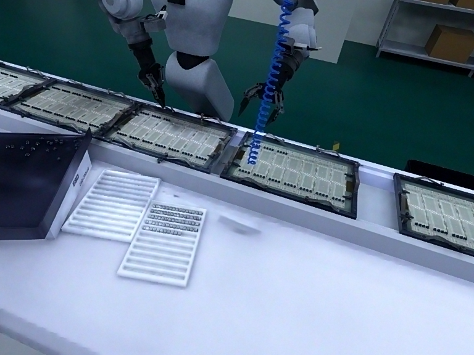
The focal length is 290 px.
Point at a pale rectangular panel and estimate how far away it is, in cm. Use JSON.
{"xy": [127, 131], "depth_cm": 90.9}
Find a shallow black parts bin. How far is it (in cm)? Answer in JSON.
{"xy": [34, 176], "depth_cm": 71.3}
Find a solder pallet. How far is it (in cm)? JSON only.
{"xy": [400, 181], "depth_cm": 86.8}
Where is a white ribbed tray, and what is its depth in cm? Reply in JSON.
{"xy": [126, 193], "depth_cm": 78.7}
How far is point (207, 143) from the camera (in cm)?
90.5
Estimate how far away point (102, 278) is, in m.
0.609
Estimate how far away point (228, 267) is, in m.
0.658
